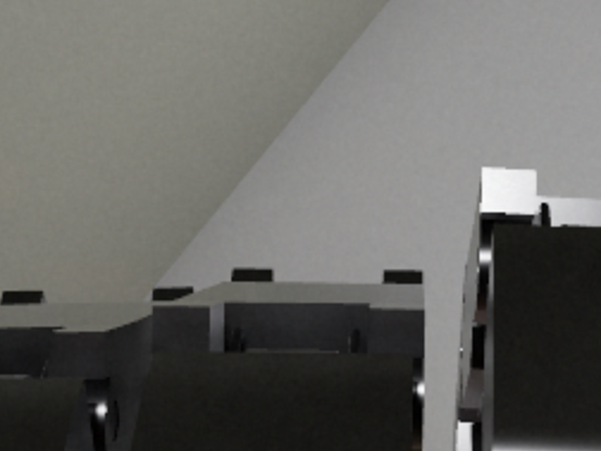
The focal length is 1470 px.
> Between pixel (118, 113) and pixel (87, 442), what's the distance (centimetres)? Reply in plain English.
The vector from pixel (118, 113) to pixel (87, 442) has a length of 102.1cm.
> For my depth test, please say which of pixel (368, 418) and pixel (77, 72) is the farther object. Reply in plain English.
Of pixel (368, 418) and pixel (77, 72), the one sitting further away is pixel (77, 72).
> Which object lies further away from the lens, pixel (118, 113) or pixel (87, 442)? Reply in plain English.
Between pixel (118, 113) and pixel (87, 442), the more distant from the lens is pixel (118, 113).
